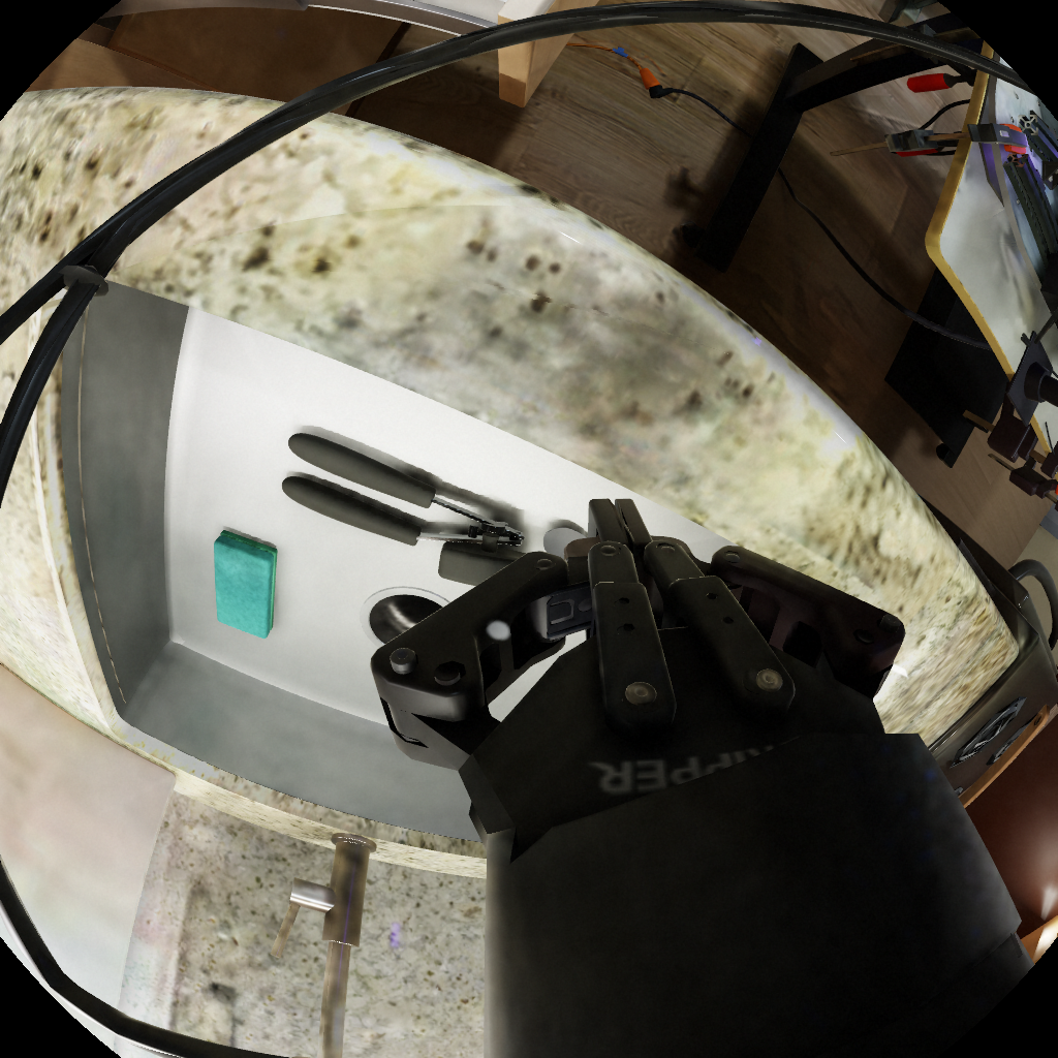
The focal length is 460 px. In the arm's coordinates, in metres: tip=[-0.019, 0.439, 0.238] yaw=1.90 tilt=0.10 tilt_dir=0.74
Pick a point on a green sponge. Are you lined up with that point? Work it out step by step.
Green sponge: pixel (234, 570)
Going straight down, the gripper lands at: (562, 402)
Gap right in the image: about -0.288 m
Gap up in the image: about -0.122 m
Image right, in the arm's axes = (cos(yaw), sin(yaw)) = (cos(1.90), sin(1.90)) = (-0.323, 0.946)
Image up, in the arm's axes = (-sin(yaw), cos(yaw)) = (-0.946, -0.323)
Move = gap right * image right + gap up * image up = -0.288 * (-0.323, 0.946) + (-0.122) * (-0.946, -0.323) = (0.208, -0.233) m
Goal = tip + move = (-0.019, 0.439) + (0.208, -0.233) = (0.189, 0.206) m
Length of the move = sqrt(0.208^2 + (-0.233)^2) = 0.312 m
Lined up (within 0.02 m)? 0.312 >= 0.02, so no
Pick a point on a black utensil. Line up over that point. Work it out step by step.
Black utensil: pixel (460, 553)
Going straight down, the gripper lands at: (562, 402)
Gap right in the image: about -0.076 m
Gap up in the image: about -0.100 m
Image right, in the arm's axes = (cos(yaw), sin(yaw)) = (cos(1.90), sin(1.90)) = (-0.323, 0.946)
Image up, in the arm's axes = (-sin(yaw), cos(yaw)) = (-0.946, -0.323)
Move = gap right * image right + gap up * image up = -0.076 * (-0.323, 0.946) + (-0.100) * (-0.946, -0.323) = (0.119, -0.040) m
Goal = tip + move = (-0.019, 0.439) + (0.119, -0.040) = (0.100, 0.399) m
Length of the move = sqrt(0.119^2 + (-0.040)^2) = 0.126 m
Lined up to begin with (within 0.02 m)? 0.126 >= 0.02, so no
